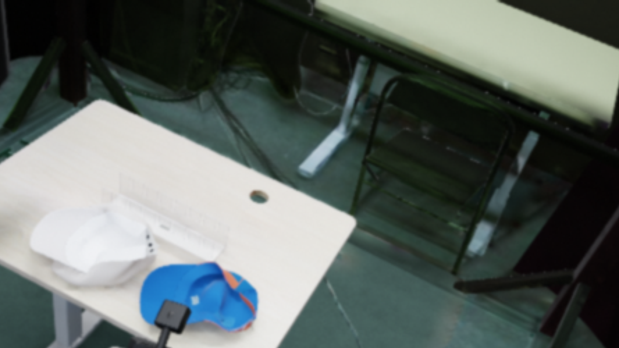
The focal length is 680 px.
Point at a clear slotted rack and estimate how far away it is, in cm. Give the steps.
Pixel: (206, 241)
Edge pixels: (104, 186), (225, 246)
Span in the image = sqrt((225 - 104)^2 + (246 - 186)^2) = 135 px
Actual span: about 30.2 cm
Distance = focal length * actual span / span in the image = 680 * 30.2 / 135 = 152.1 cm
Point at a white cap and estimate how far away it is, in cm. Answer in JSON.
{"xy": [95, 244], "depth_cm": 150.3}
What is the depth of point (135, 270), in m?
1.45
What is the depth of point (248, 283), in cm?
150.9
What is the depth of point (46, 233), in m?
1.46
